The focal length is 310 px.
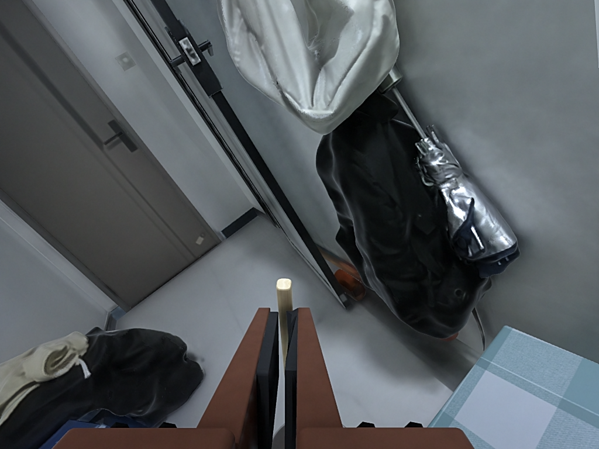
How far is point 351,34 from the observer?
14.34 inches

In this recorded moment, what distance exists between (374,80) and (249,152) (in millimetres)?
574

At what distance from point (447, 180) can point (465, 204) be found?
46 millimetres

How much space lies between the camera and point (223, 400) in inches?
2.51

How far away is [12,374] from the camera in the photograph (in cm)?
105.2

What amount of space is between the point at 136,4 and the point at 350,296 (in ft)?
4.71

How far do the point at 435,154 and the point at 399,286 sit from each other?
229mm

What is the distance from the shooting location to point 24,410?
37.28 inches

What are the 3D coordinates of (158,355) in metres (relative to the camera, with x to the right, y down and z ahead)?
(-0.547, 0.509, 1.198)

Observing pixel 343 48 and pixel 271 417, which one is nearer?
pixel 271 417

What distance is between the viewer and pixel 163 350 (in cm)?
122.3

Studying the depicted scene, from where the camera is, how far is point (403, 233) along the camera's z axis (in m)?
0.47

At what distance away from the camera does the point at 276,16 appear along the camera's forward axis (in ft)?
1.27

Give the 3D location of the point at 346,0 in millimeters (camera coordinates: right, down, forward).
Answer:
(54, -260, 360)

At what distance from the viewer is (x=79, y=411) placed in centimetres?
94.4

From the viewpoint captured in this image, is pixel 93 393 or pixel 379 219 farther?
pixel 93 393

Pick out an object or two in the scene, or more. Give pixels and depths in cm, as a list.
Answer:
- black bag (403,234): 47.6 cm
- silver umbrella (488,239): 45.3 cm
- black-framed glass door (169,32): 77.5 cm
- cream cloth (30,365): 103.0 cm

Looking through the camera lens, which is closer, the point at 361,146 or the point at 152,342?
the point at 361,146
